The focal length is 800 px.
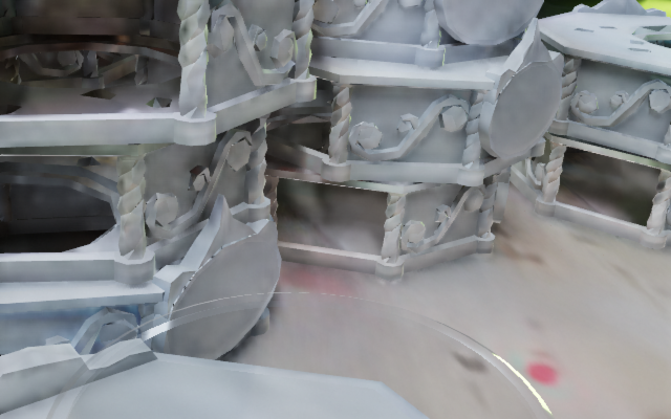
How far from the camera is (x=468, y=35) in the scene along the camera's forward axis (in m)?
0.256

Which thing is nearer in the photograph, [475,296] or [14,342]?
[14,342]

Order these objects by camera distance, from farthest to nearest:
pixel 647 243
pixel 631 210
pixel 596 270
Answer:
pixel 631 210
pixel 647 243
pixel 596 270

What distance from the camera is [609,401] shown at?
0.727ft

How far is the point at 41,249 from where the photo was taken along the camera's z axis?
0.279 meters

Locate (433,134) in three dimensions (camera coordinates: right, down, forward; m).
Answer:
(0.032, -0.024, 0.259)

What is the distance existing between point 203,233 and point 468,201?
4.66 inches

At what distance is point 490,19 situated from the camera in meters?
0.261

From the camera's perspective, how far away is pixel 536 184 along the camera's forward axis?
34.6 centimetres

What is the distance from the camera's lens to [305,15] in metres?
0.201

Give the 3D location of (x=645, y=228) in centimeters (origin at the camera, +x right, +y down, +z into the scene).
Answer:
(12.4, 0.8, 31.8)

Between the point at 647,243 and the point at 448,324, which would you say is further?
the point at 647,243

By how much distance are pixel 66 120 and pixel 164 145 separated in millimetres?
24

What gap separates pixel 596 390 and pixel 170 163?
0.440 ft

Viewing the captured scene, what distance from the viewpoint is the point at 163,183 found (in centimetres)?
19.2

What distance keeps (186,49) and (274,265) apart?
0.083 metres

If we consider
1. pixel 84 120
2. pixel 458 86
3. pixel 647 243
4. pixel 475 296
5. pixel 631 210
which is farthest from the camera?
pixel 631 210

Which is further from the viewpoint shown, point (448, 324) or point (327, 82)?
point (327, 82)

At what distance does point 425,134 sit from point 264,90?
0.078m

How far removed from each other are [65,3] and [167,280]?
0.380ft

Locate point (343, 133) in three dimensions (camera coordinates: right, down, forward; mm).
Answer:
(2, -24, 253)

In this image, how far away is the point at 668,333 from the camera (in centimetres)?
25.8

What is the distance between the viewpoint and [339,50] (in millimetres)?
257
